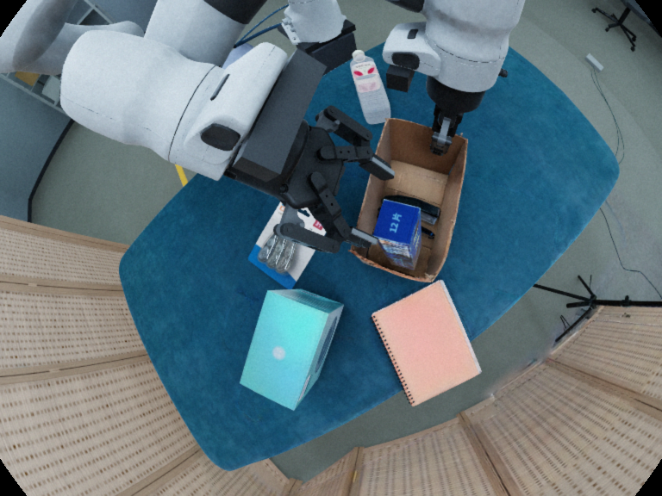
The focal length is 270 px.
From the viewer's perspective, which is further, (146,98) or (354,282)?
(354,282)

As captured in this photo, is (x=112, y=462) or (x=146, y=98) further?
(x=112, y=462)

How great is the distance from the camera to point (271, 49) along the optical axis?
12.9 centimetres

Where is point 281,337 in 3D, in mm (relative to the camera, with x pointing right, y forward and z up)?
(-70, 366, -128)

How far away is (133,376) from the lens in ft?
2.669

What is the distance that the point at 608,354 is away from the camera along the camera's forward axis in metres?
0.601

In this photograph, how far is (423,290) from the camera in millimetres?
473

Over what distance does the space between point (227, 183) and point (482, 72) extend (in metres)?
0.569

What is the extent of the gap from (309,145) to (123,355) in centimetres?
116.5

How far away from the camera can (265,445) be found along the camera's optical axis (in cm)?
49.4

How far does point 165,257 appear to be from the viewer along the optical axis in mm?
618

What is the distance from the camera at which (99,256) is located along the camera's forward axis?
3.842 feet

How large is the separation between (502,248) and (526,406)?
827mm

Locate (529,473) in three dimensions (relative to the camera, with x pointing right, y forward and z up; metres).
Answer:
(0.574, 0.430, -0.651)

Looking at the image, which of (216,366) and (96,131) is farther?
(216,366)

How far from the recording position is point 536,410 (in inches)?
27.06

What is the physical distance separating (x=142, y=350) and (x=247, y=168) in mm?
1227

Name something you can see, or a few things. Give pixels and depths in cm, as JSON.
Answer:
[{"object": "black tripod", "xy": [593, 305], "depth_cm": 70.5}, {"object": "spiral notebook", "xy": [443, 341], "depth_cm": 45.1}, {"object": "blue cookie box", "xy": [404, 251], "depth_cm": 33.8}, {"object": "turquoise product box", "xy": [290, 330], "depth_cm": 36.5}, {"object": "clear plastic bottle", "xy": [365, 81], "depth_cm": 50.6}]
